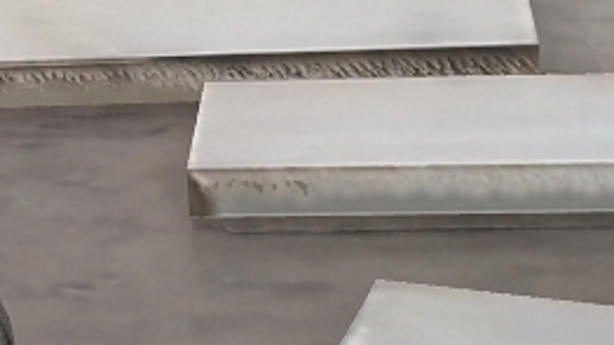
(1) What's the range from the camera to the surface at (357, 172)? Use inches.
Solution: 34.1
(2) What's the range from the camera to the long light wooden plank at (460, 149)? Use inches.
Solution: 34.5
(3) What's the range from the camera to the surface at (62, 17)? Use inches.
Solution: 39.2
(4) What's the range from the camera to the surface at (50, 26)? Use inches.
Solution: 38.9
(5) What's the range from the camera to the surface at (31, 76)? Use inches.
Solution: 37.8
